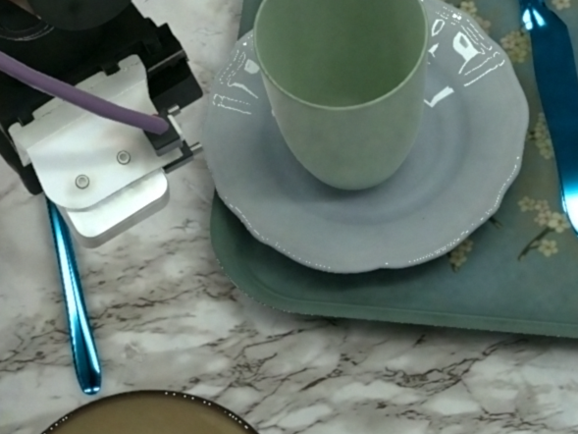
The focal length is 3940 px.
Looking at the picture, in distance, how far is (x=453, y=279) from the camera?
1.80 metres

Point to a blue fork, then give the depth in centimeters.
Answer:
(82, 348), 180.2 centimeters

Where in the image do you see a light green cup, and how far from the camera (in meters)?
(310, 54), 1.804 meters

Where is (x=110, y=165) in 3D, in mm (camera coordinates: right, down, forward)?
(-70, -20, 1541)

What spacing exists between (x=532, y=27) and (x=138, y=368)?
0.816 ft

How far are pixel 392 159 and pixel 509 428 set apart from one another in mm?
133

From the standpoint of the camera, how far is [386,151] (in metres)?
1.77

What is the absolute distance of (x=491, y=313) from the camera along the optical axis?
1796 millimetres

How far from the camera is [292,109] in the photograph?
173.1cm

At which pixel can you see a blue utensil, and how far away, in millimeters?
(570, 143), 1828 millimeters

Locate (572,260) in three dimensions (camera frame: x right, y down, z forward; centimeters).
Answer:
(13.0, 2.0, 180.5)

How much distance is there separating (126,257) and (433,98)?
0.528 feet

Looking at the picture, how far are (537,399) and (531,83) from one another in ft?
0.52

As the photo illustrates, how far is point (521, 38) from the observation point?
1858 millimetres

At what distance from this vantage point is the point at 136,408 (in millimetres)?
1730

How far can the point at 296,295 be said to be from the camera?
1.81 m

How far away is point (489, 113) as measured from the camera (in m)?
1.82
